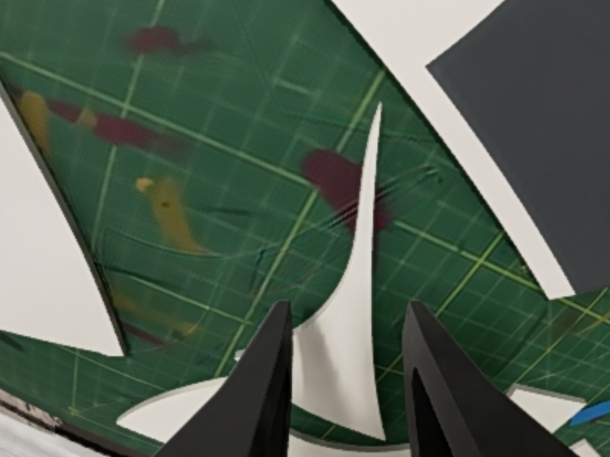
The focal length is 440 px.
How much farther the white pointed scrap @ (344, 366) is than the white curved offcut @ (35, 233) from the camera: 2.0 cm.
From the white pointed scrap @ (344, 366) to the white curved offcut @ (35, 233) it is 10.1 cm.
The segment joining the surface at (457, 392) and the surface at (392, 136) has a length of 5.8 cm.
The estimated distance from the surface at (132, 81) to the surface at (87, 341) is 8.9 cm.
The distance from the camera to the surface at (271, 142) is 9.9 cm.
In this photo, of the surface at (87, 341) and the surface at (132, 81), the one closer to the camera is the surface at (132, 81).
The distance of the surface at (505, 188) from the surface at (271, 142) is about 5.7 cm.
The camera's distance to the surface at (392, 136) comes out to 9.7 cm.
